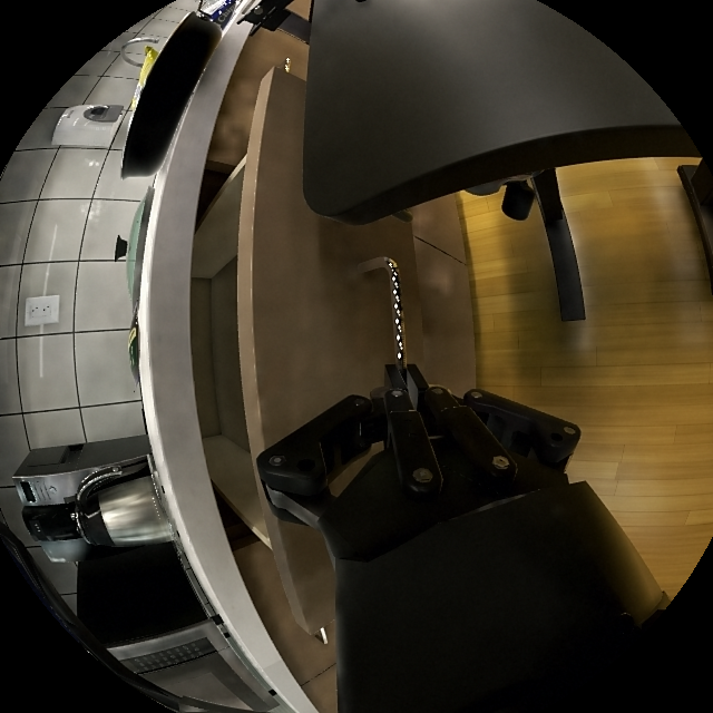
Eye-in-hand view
The black frying pan seen at (164, 117) is positioned to the gripper's left.
To bring the jaws onto the black frying pan seen at (164, 117) vertically in the wrist view, the gripper should travel 10.3 inches up.
Only counting the approach direction, the black frying pan seen at (164, 117) is forward of the fingertip plane by 4.0 inches.
